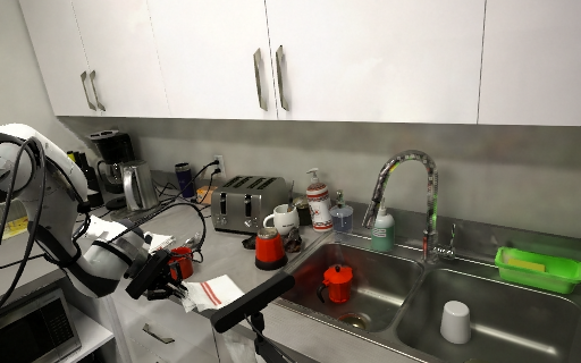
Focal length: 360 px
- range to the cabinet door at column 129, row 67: 1.45 metres
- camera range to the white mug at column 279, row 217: 1.38 metres
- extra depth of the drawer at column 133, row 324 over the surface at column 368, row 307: 0.27 metres
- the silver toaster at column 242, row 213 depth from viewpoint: 1.45 metres
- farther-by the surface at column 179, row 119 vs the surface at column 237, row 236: 0.45 metres
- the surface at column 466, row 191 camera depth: 1.18 metres
